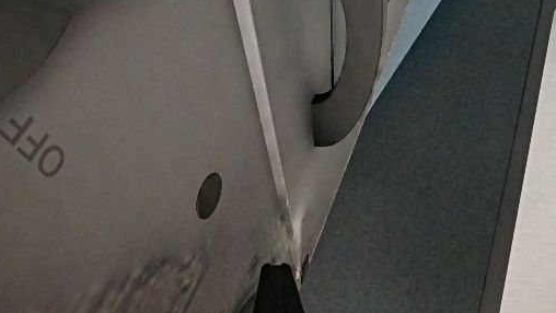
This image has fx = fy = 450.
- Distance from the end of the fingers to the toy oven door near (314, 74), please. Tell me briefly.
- Looks like 9.4 cm.
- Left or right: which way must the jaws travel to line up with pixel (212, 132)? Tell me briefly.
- Looks like left.
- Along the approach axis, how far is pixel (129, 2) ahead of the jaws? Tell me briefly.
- Approximately 1.1 cm.
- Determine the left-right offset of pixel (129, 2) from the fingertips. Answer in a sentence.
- It's 2.5 cm left.
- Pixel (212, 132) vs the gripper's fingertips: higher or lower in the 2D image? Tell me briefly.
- In the 2D image, pixel (212, 132) appears higher than the gripper's fingertips.
